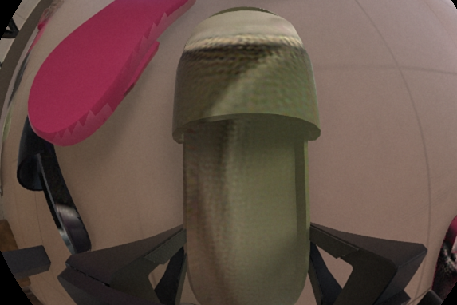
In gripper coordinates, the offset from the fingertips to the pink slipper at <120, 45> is 10.0 centimetres to the left, 13.7 centimetres up and 2.0 centimetres forward.
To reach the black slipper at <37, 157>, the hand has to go left.
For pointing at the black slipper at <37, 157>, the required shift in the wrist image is up.
